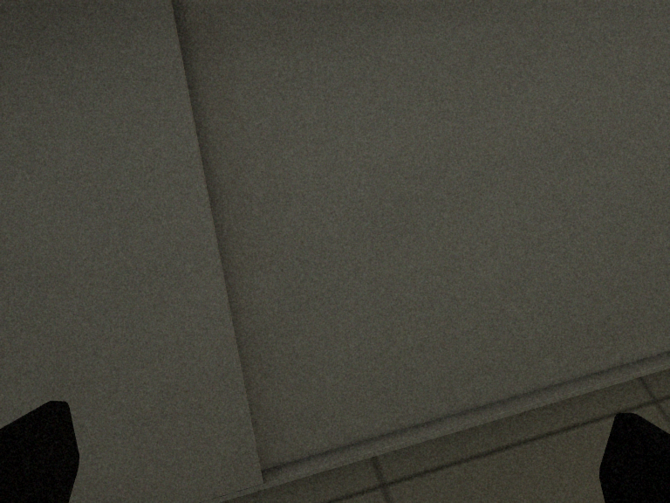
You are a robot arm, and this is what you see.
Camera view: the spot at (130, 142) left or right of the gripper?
left
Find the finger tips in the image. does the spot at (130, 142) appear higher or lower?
higher
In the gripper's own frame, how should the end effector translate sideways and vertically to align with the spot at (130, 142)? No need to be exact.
left: 13 cm, then down: 5 cm
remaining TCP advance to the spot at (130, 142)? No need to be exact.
30 cm
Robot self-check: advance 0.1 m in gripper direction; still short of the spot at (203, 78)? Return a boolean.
true
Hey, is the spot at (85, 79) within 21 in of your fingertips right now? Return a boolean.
true
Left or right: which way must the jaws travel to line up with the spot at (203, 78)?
left
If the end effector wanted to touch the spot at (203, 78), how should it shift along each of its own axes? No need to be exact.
left: 9 cm, then down: 2 cm, then forward: 32 cm
